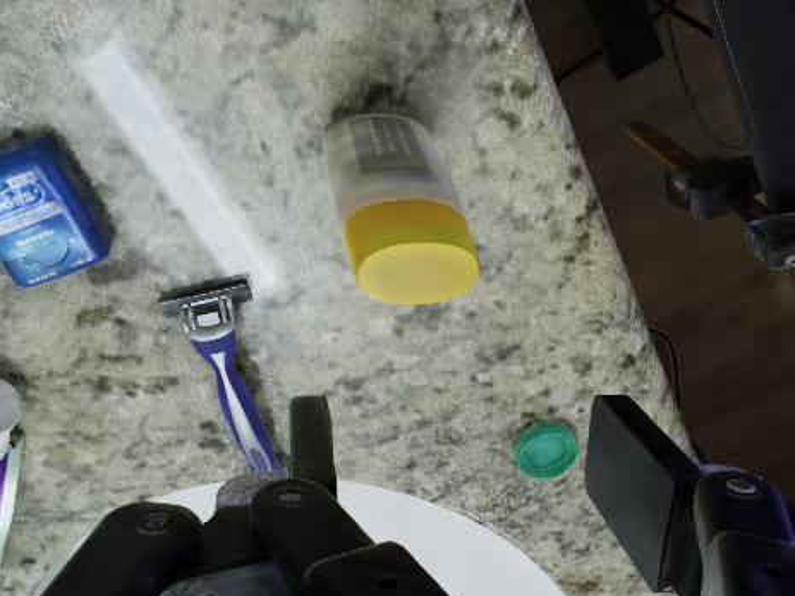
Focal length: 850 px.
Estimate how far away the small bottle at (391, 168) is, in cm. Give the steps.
Actual span: about 4.0 cm
Endpoints: (326, 180), (442, 160)
Apparent span = sqrt((442 - 326)^2 + (180 - 160)^2) = 118 px
Depth = focal length * actual span / apparent span = 850 * 4.0 / 118 = 28.8 cm
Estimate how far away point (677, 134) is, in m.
1.254
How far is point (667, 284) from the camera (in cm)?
139.6
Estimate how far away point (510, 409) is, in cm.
41.5
